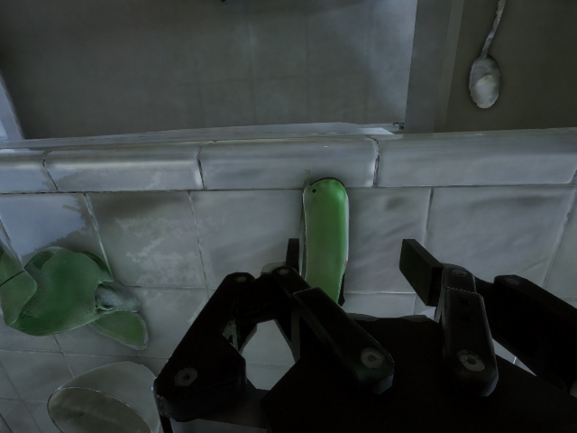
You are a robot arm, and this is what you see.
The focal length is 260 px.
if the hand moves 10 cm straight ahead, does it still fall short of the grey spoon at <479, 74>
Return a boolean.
True
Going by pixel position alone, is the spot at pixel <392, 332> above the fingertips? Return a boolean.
False.
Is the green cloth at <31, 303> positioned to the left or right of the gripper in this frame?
Left.
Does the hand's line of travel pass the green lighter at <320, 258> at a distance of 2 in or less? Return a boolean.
True
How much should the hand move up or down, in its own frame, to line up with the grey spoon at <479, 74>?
0.143 m up.
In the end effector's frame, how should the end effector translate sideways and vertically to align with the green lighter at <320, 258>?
0.012 m to the left, then 0.037 m down.
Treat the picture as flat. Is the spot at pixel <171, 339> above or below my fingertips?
Below.
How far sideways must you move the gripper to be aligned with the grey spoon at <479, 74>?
0.205 m to the right.
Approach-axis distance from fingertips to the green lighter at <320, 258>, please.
Approximately 0.057 m.
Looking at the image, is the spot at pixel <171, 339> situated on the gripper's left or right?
Left.
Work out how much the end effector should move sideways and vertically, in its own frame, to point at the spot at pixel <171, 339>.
0.188 m to the left, then 0.174 m down.
